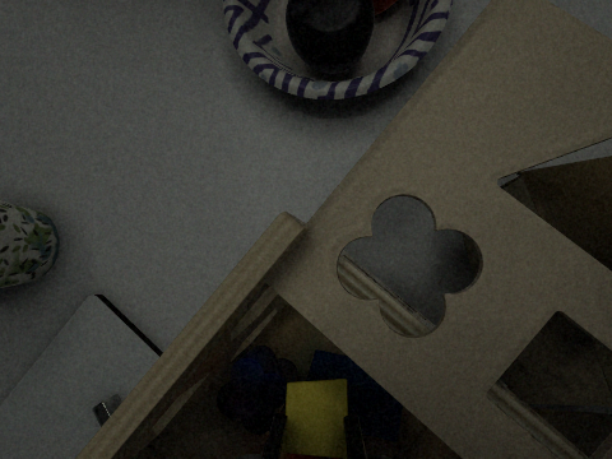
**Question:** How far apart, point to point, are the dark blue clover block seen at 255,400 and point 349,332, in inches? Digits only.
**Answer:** 5.0

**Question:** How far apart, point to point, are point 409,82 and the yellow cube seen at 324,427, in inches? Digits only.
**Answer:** 8.9

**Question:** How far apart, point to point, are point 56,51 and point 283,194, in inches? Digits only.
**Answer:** 9.1

